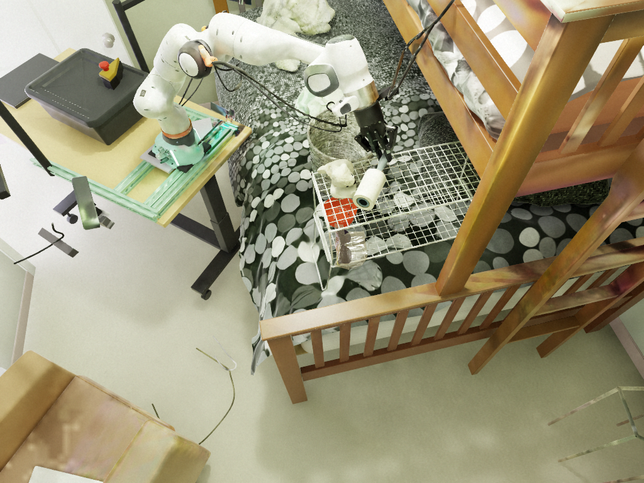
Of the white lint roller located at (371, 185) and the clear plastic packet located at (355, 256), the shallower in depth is the white lint roller.
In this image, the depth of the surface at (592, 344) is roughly two hundred twenty-one centimetres.
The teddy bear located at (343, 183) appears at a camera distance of one hundred twenty-four centimetres.
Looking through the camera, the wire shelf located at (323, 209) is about one hundred twenty-eight centimetres away.
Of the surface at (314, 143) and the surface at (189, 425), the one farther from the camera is the surface at (189, 425).
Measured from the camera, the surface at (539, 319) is one hundred eighty-five centimetres away.
